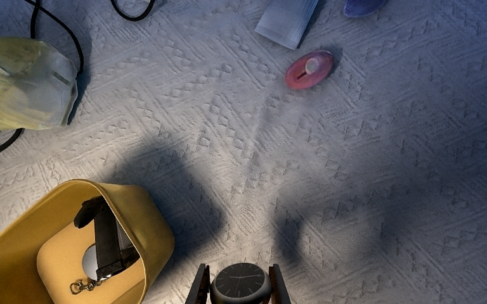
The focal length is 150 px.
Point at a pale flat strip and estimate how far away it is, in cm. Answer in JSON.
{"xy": [276, 19], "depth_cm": 16.7}
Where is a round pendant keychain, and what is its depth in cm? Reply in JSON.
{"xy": [87, 265], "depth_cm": 15.4}
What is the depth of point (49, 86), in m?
0.157
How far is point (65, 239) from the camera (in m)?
0.167
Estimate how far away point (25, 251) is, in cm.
15.7
